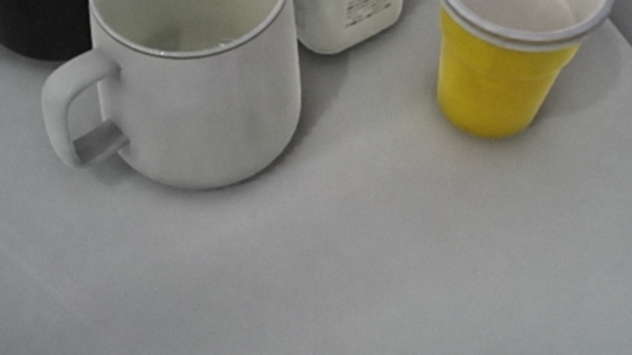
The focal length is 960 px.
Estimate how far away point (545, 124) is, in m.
0.463
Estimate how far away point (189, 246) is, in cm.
42.1
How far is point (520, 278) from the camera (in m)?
0.414
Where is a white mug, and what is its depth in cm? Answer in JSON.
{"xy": [197, 0], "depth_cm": 46.2}
